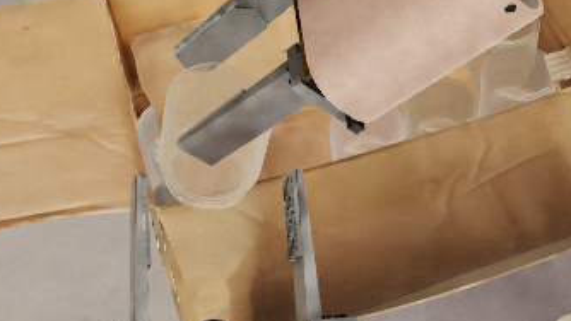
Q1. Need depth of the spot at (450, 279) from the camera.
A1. Approximately 0.77 metres.

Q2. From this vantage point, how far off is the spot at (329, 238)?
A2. Approximately 0.81 metres.

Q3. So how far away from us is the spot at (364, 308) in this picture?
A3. Approximately 0.77 metres.

